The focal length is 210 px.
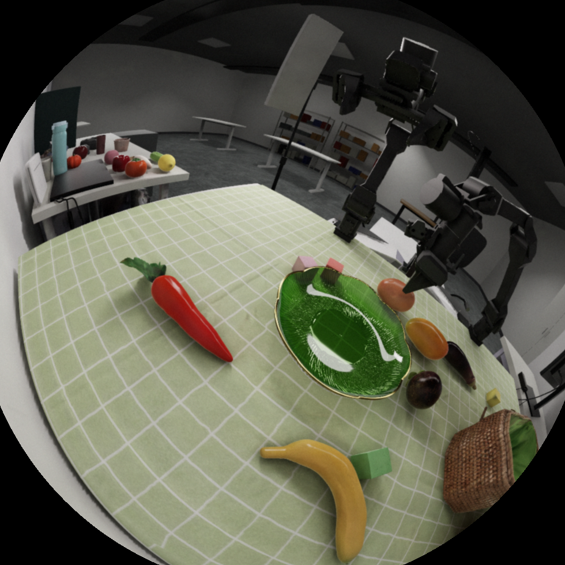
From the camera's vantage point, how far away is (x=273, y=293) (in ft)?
1.15

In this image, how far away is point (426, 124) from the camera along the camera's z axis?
0.546 feet

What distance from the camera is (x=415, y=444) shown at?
210 millimetres

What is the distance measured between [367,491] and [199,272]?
1.313 ft

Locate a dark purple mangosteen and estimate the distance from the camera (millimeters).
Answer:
(425, 385), 235 millimeters

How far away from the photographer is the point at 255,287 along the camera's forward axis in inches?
13.63

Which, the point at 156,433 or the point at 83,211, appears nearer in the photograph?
the point at 156,433

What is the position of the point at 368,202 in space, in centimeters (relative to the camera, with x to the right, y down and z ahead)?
(23.1, -21.7, 51.0)

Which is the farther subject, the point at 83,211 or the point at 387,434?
the point at 83,211

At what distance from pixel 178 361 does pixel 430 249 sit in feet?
1.48

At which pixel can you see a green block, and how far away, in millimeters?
(374, 460), 159 millimeters

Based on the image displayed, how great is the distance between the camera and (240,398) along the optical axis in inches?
8.24

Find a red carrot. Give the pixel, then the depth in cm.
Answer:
(206,335), 22.6 cm

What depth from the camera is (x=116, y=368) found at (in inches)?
6.81

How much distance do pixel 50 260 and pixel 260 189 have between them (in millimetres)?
663

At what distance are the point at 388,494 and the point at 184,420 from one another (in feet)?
0.89

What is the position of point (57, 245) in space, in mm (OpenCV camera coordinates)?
(-431, -71, 234)

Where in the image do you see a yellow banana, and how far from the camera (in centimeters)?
[355,504], 11.6 centimeters

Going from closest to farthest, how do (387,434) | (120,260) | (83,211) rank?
(387,434) < (120,260) < (83,211)

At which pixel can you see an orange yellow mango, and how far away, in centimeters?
(417, 327), 34.8 centimeters

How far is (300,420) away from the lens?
21.1 centimetres

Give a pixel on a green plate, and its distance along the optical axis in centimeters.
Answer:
(321, 343), 30.0 centimeters

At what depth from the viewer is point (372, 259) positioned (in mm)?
591
